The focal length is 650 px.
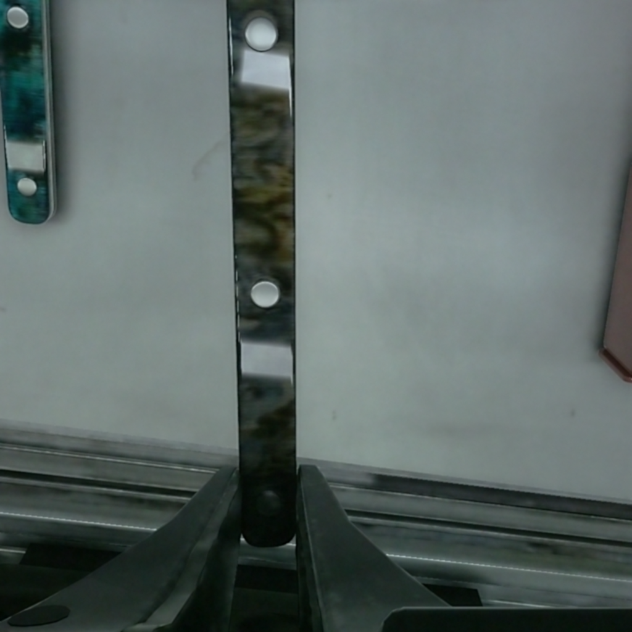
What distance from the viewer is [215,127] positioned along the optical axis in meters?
0.20

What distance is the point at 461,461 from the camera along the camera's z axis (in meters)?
0.24

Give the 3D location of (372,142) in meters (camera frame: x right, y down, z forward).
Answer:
(0.017, -0.053, 0.200)

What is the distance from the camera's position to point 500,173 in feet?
0.67

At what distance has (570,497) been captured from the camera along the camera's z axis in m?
0.28

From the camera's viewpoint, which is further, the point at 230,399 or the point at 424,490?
the point at 424,490

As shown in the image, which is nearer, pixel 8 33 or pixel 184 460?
pixel 8 33

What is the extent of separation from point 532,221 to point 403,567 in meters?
0.14

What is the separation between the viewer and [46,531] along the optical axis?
25.1 centimetres

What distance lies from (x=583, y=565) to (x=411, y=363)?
0.12 meters

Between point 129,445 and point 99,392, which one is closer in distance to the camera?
point 99,392

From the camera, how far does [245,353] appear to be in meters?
0.13

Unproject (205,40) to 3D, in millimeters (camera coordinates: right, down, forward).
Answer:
(-32, -79, 188)

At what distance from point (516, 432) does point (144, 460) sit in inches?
5.64

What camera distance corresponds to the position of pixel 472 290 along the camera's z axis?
0.719ft

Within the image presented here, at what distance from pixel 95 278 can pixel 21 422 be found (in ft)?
0.24

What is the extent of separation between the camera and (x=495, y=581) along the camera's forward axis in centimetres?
26.5

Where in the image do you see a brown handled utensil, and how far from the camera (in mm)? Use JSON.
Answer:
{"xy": [257, 369], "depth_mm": 130}
